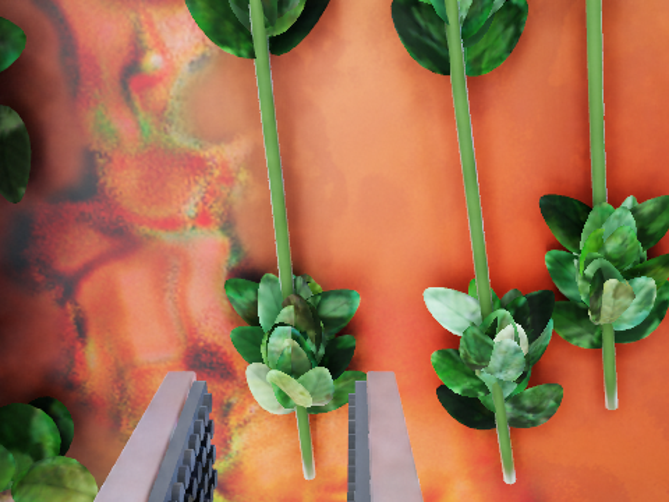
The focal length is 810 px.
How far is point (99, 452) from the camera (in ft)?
1.25

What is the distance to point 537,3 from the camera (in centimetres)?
30.7

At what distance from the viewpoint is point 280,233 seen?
318 millimetres

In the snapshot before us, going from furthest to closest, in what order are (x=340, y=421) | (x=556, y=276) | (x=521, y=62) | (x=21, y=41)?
1. (x=340, y=421)
2. (x=556, y=276)
3. (x=521, y=62)
4. (x=21, y=41)

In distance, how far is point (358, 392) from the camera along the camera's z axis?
127 millimetres

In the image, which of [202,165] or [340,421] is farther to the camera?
[340,421]

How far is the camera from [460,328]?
341mm

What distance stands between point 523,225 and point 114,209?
17.0 cm

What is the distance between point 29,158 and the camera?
312mm

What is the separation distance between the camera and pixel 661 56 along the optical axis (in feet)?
1.03

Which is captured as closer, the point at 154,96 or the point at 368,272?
the point at 154,96

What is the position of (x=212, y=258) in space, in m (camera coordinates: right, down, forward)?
(-0.052, 0.003, 0.344)

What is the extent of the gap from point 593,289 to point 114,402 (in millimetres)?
215

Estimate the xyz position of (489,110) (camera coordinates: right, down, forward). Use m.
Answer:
(0.062, -0.056, 0.322)

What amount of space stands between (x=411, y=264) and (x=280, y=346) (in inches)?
2.59

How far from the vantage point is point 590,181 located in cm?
33.3

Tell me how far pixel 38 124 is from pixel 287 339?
0.428 feet
